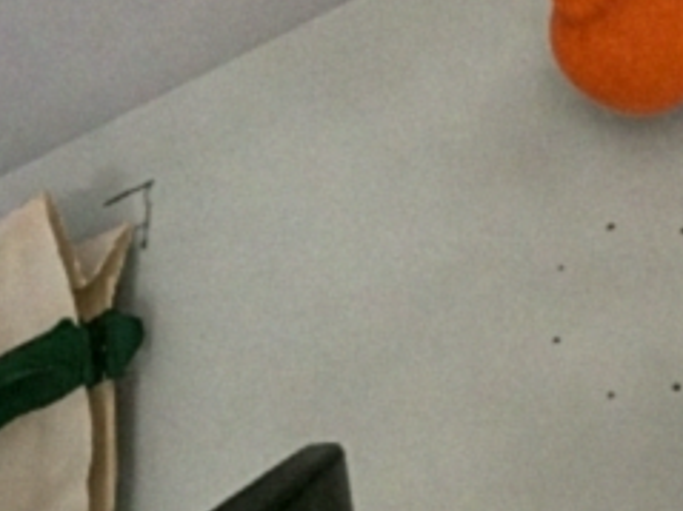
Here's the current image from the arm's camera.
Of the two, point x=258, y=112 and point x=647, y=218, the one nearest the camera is point x=647, y=218.
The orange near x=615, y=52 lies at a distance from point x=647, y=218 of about 8 centimeters.
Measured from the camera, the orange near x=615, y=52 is 29 centimeters away.
